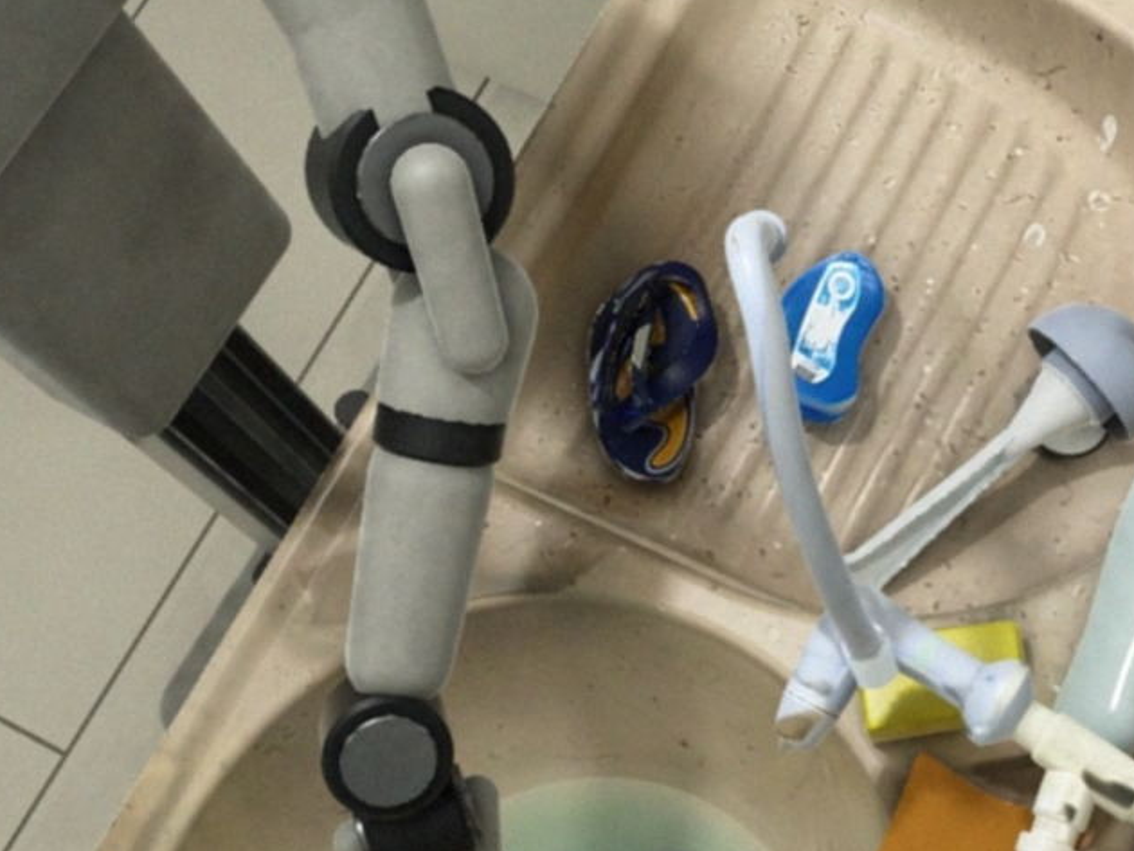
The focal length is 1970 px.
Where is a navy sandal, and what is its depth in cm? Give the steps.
Location: (634, 375)
Edge pixels: (615, 469), (677, 260)
Apparent size = √((677 − 615)² + (469 − 260)²) = 218 px
Actual size ≈ 13.4 cm
Distance from the camera = focal length × actual size ÷ apparent size = 1970 × 13.4 ÷ 218 = 121.1 cm
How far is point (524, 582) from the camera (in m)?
1.128
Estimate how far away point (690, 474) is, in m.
1.214
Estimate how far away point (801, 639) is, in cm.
109.8
